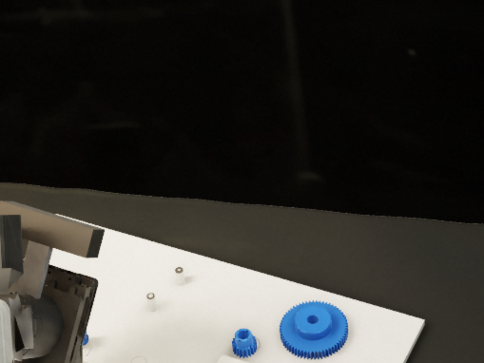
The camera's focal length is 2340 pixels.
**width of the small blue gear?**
0.02 m

